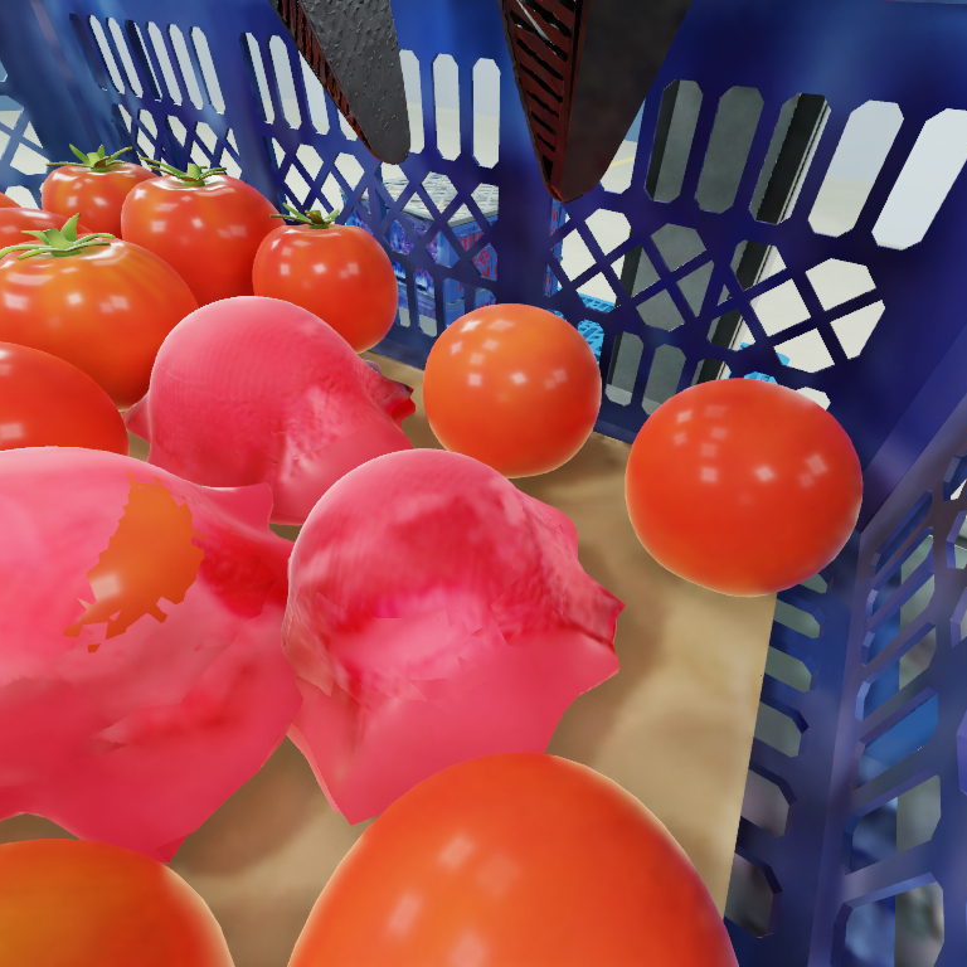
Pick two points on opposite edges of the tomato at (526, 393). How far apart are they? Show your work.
Actual span ~ 6.0 cm
Edge pixels: (431, 350), (594, 425)
Span in pixels = sqrt((594 - 431)**2 + (425 - 350)**2) = 179 px
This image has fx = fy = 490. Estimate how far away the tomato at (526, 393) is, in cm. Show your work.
Distance = focal length * actual span / span in pixels = 490 * 6.0 / 179 = 16.4 cm
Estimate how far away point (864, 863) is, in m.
0.104
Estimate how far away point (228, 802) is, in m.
0.105
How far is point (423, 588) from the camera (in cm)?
9.2
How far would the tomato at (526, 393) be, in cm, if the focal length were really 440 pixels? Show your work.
Distance = focal length * actual span / span in pixels = 440 * 6.0 / 179 = 14.7 cm
